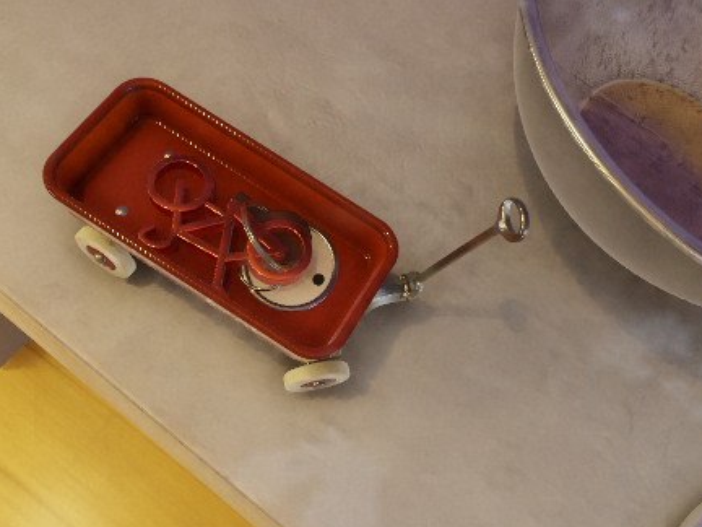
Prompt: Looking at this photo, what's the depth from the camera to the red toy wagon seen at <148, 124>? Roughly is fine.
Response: 23 cm.

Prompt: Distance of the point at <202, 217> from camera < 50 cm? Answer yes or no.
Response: yes

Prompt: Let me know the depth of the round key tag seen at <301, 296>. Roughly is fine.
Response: Looks like 22 cm.

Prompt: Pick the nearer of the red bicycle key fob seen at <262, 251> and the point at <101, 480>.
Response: It's the red bicycle key fob seen at <262, 251>.

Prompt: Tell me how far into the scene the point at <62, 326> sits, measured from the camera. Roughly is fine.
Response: It's roughly 23 cm from the lens.

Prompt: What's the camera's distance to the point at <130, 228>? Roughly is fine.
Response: About 22 cm.

